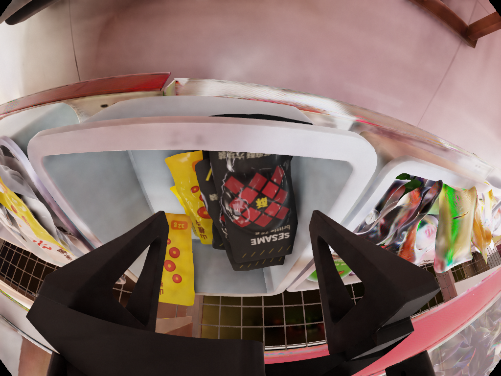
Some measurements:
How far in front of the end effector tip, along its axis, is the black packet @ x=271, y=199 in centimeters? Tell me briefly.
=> Roughly 7.4 centimeters.
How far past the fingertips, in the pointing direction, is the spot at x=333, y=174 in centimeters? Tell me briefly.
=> 4.6 centimeters ahead.
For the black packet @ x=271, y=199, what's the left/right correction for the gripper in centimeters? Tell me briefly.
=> 3.0 centimeters to the right or so.
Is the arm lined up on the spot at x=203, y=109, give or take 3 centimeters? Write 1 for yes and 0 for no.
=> 0
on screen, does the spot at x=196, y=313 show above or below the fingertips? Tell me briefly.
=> The spot at x=196, y=313 appears below the fingertips in the image.
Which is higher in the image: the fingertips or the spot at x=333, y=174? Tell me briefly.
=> In the image, the spot at x=333, y=174 appears higher than the fingertips.
